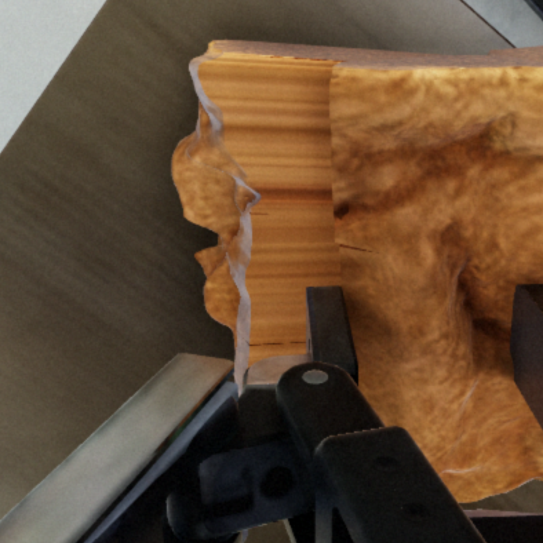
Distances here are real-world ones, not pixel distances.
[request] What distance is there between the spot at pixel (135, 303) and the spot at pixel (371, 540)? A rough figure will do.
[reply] approx 15 cm
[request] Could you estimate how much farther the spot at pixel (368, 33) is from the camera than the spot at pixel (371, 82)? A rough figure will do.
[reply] Roughly 7 cm farther from the camera.
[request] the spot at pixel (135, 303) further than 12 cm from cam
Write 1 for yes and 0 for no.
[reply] 1
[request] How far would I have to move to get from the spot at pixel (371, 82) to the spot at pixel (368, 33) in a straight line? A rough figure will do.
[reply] I get 7 cm.
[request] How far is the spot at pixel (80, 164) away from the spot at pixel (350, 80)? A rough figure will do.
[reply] My estimate is 10 cm.
